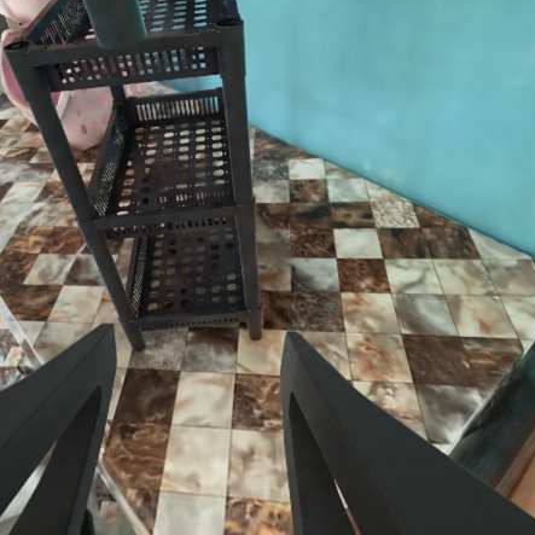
Input: Would the tool's pointing direction hit within 0.5 inches of point (243, 138)? Yes or no?
Output: No.
Input: Do I correct left or right to get aligned with point (237, 214)?
Output: Right.
Input: need to line the fingers up with point (193, 160), which way, left or right?
Output: Left.
Input: Question for the scene: gripper goes 6.8 inches ahead in its facing direction — is point (243, 138) still beyond it? Yes or no?
Output: Yes.
Input: How far ahead of the fingertips is point (193, 160), measured along the gripper's pointing direction, in inches? Round it.
Output: 17 inches.
